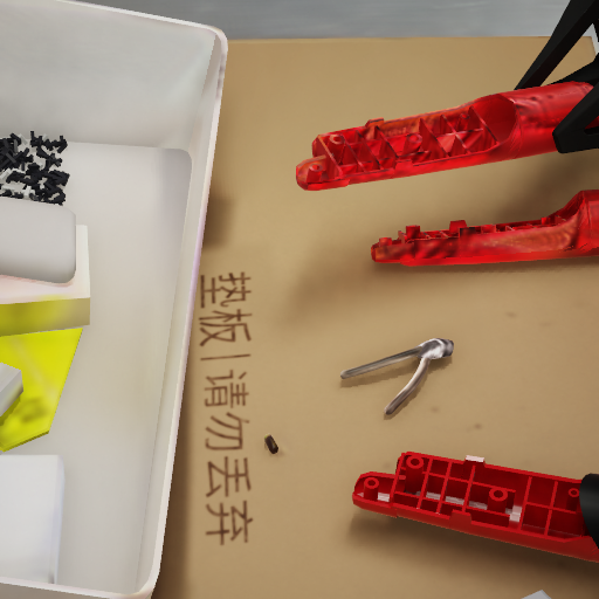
**Question:** Please determine how far apart point (516,513) and point (205,243) are. Measure in m. Round it. Tell me briefly.
**Answer:** Roughly 0.24 meters.

**Question:** In three-dimensional space, how far apart are point (243,133) and point (264,322)? Measure in m. Round it. Tell me briefly.
**Answer:** I get 0.15 meters.

**Question:** quick q: point (53,593) farther from cam than point (399,206)? True or false?
**Answer:** False.

**Question:** Looking at this photo, what's the depth of point (264,322)? Measure in m. Round it. Tell me briefly.
**Answer:** 1.03 meters, roughly.

**Question:** How far is point (378,247) from where the picture was taken? Measure in m. Round it. Tell me briefly.
**Answer:** 1.05 meters.

